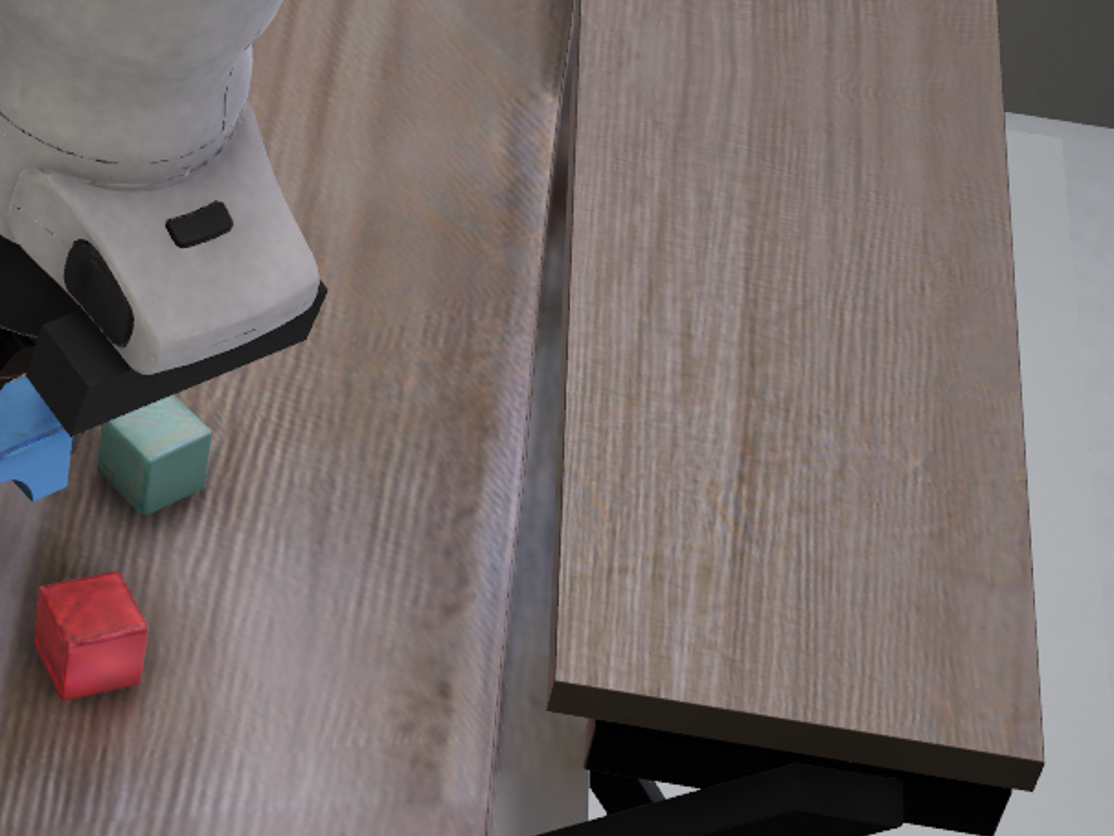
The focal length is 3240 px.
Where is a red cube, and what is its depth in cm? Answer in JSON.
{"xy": [85, 621], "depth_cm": 109.4}
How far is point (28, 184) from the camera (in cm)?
94.2
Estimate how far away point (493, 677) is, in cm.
113.5
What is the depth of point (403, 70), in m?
1.377
